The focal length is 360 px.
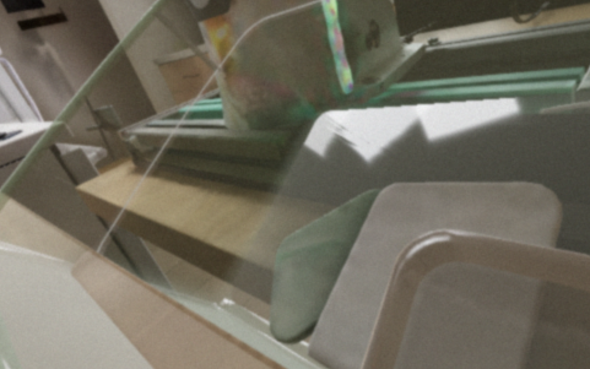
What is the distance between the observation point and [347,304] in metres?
0.145

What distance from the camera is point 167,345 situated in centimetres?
10.4

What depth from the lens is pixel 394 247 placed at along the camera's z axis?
0.480ft

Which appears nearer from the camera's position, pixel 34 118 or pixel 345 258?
pixel 345 258

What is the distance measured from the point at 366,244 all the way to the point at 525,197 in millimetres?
66

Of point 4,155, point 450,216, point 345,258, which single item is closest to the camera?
point 450,216

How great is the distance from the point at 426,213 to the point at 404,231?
12 millimetres

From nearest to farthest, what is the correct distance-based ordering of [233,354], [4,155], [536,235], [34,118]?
[233,354] → [536,235] → [4,155] → [34,118]

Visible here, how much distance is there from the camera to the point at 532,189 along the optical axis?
128mm

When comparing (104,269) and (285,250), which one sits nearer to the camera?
(104,269)

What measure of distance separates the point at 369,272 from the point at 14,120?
1787 millimetres

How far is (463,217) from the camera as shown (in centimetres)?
13.7

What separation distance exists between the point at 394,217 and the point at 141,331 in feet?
0.339

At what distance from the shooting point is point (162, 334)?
109 mm

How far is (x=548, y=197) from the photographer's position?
0.406 ft

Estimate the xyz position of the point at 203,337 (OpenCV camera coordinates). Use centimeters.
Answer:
(-2.5, 4.3, 10.2)

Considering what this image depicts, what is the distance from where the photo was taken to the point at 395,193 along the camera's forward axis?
159mm

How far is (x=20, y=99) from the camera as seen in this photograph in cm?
152.0

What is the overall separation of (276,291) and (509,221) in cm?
11.1

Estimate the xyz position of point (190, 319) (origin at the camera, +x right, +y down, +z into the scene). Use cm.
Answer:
(-3.1, 4.1, 11.1)

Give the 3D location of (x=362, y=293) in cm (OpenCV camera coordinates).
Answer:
(2.9, 4.5, 14.4)

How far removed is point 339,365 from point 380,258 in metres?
0.045

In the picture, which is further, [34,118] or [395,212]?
[34,118]
